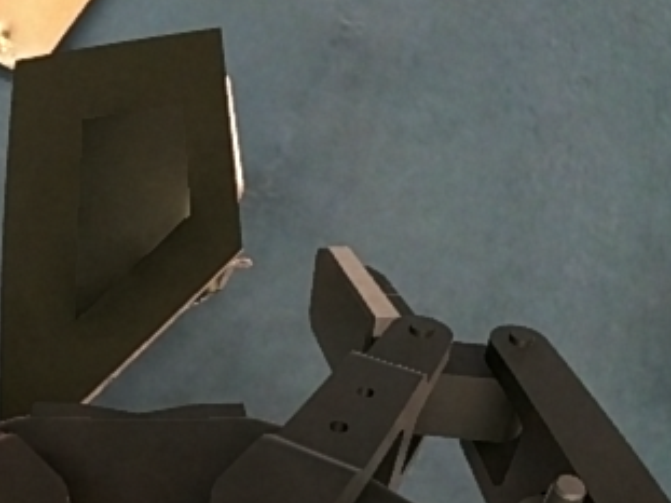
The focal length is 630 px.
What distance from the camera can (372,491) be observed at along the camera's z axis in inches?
3.05

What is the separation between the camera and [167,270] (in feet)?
0.535

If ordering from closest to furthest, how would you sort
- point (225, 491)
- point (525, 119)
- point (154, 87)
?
point (225, 491)
point (154, 87)
point (525, 119)

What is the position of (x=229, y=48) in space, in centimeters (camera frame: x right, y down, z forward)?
(-4.8, -9.7, 28.8)

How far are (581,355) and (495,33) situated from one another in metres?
0.176

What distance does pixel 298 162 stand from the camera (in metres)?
0.289

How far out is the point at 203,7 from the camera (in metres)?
0.287

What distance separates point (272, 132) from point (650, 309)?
0.235 m

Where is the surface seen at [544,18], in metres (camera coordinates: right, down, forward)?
(0.129, -0.129, 0.344)

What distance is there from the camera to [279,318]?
0.278 meters

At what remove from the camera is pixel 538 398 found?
0.098 meters

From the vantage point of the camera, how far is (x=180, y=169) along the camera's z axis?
0.170 metres

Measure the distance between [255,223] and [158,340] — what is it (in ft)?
0.219

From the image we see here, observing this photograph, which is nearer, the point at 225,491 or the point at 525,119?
the point at 225,491

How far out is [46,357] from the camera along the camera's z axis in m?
0.154

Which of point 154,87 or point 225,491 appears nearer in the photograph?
point 225,491

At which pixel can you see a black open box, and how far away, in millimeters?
[117,232], 164 millimeters

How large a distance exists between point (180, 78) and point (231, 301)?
120mm
